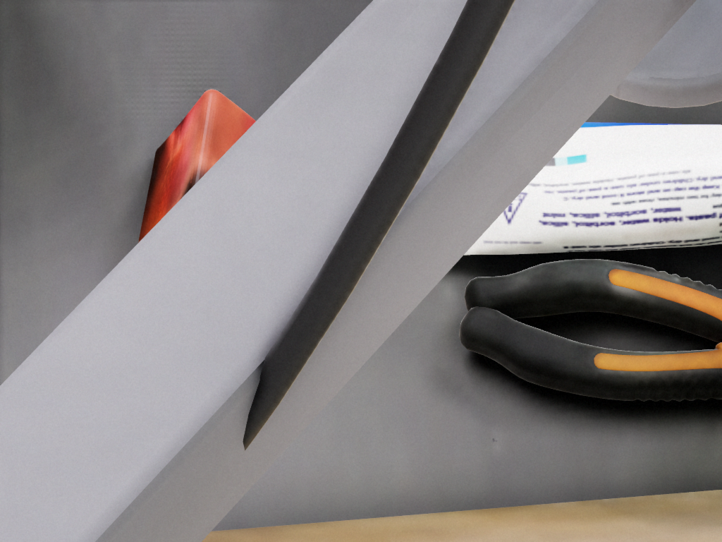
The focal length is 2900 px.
Tell me the distance between the pliers at (x=587, y=373) and the spot at pixel (x=403, y=449). Reply in plain English.
The actual distance between the pliers at (x=587, y=373) and the spot at pixel (x=403, y=449) is close to 5.9 cm.
What's the depth to the pliers at (x=587, y=373)? Reply in plain English.
In this image, the depth of the pliers at (x=587, y=373) is roughly 84.7 cm.
What depth does the camera see the spot at pixel (x=437, y=514) at? Reply in plain English.
Looking through the camera, the spot at pixel (x=437, y=514) is about 80.3 cm away.
